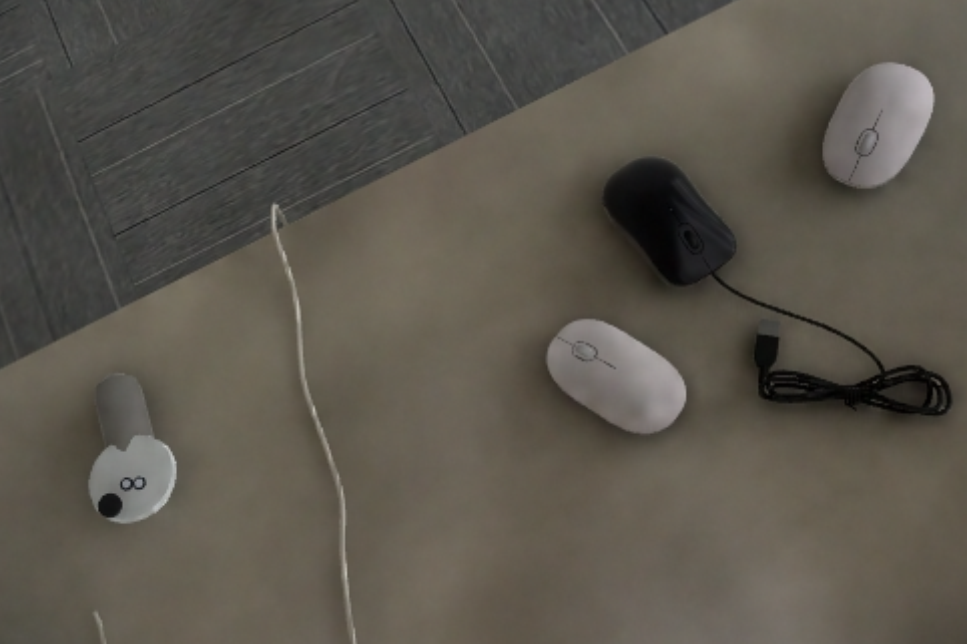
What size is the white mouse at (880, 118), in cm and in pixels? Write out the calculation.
Real span: about 9.5 cm
Edges: (848, 184), (907, 66)
Apparent span = sqrt((907 - 848)^2 + (184 - 66)^2) = 132 px
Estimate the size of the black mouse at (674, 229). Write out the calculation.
Real span: about 9.9 cm
Edges: (623, 166), (710, 273)
Apparent span = sqrt((710 - 623)^2 + (273 - 166)^2) = 138 px
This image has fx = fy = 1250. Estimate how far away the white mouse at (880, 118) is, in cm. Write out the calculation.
Distance = focal length * real span / apparent span = 1250 * 9.5 / 132 = 90.0 cm
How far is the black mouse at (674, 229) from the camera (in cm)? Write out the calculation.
Distance = focal length * real span / apparent span = 1250 * 9.9 / 138 = 89.7 cm
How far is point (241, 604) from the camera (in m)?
0.863
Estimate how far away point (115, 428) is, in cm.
89.3
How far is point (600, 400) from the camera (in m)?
0.833
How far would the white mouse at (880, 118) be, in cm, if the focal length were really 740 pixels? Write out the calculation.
Distance = focal length * real span / apparent span = 740 * 9.5 / 132 = 53.3 cm
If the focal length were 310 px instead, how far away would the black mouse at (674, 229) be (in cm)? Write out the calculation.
Distance = focal length * real span / apparent span = 310 * 9.9 / 138 = 22.2 cm
